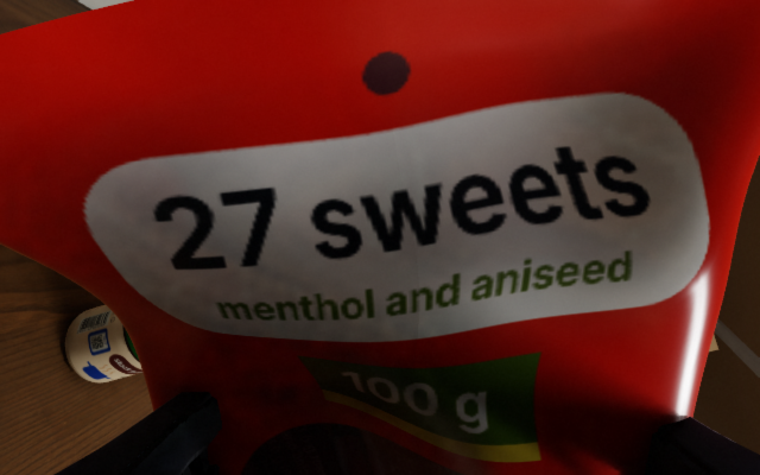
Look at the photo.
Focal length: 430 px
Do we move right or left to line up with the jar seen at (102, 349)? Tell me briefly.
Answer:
Left, judging by the image.
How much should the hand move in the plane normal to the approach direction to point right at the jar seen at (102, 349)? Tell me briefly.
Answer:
Shift 234 mm to the left and 162 mm down.
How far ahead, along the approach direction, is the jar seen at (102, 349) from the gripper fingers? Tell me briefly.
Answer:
About 186 mm along the axis.
